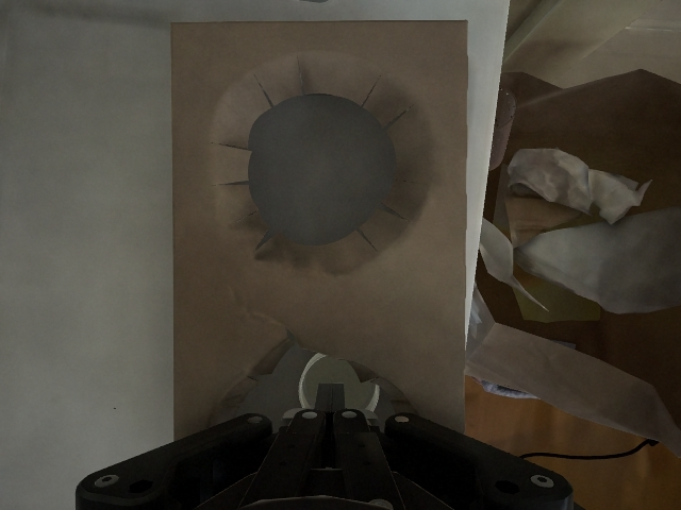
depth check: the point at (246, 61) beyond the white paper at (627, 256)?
No.
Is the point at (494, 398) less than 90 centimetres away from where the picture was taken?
No.
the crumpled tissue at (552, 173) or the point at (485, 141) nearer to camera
That's the point at (485, 141).
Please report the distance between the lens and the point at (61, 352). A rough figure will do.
I'd say 23 centimetres.
